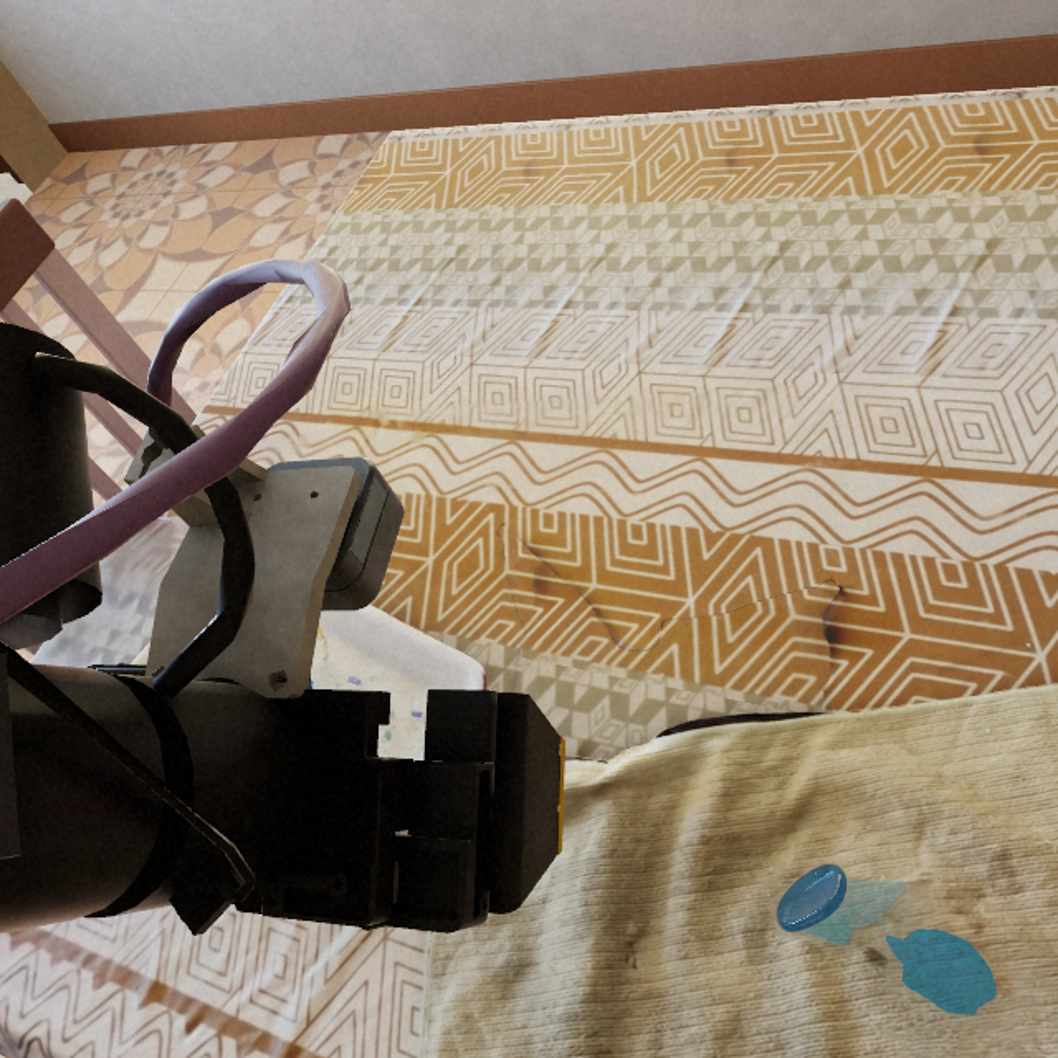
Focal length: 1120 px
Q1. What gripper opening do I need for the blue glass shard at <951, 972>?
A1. 32 millimeters.

